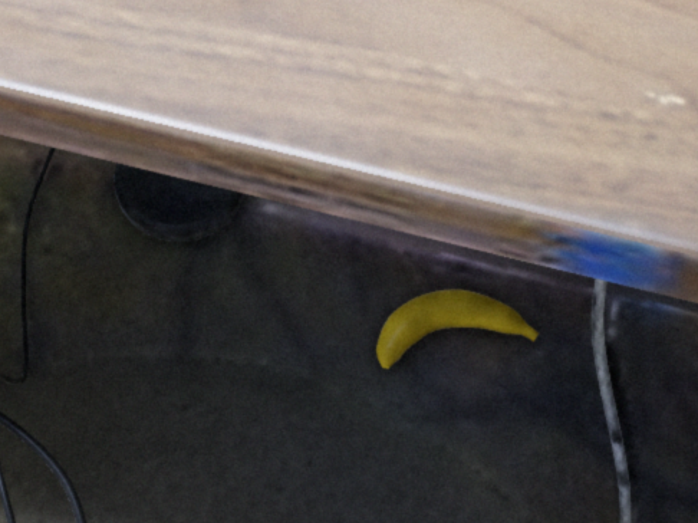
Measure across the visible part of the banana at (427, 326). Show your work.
Physical span ≈ 13.8 cm
Endpoints: (379, 335), (515, 310)
Apparent span = sqrt((515 - 379)^2 + (335 - 310)^2) = 138 px
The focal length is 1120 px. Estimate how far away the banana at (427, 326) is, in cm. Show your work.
Distance = focal length * physical span / apparent span = 1120 * 13.8 / 138 = 112.0 cm
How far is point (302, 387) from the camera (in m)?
1.100
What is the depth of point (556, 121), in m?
0.246
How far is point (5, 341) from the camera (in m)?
1.114
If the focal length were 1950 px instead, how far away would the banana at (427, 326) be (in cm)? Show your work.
Distance = focal length * physical span / apparent span = 1950 * 13.8 / 138 = 195.0 cm
